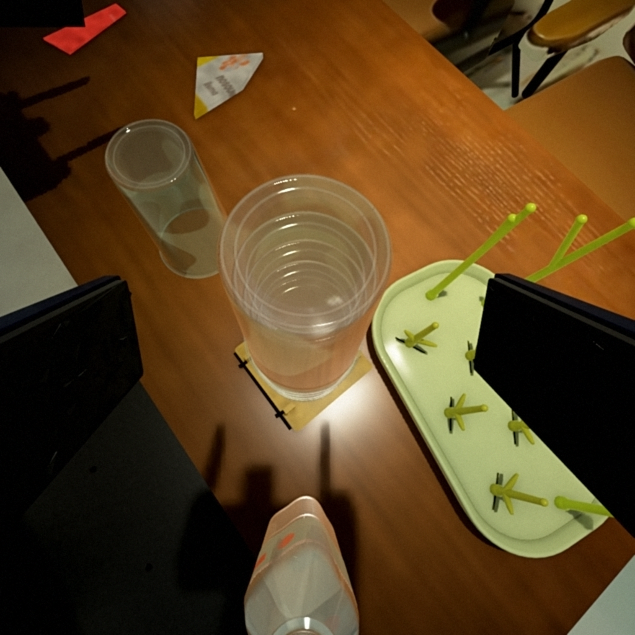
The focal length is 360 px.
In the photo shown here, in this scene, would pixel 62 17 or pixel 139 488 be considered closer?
pixel 62 17

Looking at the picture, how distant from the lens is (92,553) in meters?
0.550

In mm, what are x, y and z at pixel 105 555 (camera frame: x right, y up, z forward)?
(-329, -369, 550)

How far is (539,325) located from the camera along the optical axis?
0.225 feet

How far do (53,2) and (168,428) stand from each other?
0.550 meters

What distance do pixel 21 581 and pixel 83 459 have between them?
0.587ft

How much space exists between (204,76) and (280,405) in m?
0.456

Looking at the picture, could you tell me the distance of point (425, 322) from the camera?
38.9cm

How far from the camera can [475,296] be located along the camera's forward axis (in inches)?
15.82

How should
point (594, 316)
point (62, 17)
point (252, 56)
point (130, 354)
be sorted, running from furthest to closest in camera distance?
point (252, 56) > point (62, 17) > point (130, 354) > point (594, 316)

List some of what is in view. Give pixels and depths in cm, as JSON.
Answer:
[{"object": "clear plastic cup", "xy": [287, 278], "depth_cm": 13.9}, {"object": "clear plastic bottle", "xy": [296, 582], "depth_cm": 18.4}, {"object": "flat red strip", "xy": [77, 35], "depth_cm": 50.8}]

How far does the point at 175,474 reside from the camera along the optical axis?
587mm

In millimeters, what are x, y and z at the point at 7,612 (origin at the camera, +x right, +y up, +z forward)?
(-446, -426, 513)

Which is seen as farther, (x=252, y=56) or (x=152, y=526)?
(x=152, y=526)

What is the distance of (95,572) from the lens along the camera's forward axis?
54.4 centimetres

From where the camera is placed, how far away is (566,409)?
62 millimetres

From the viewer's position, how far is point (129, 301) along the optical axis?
0.280ft
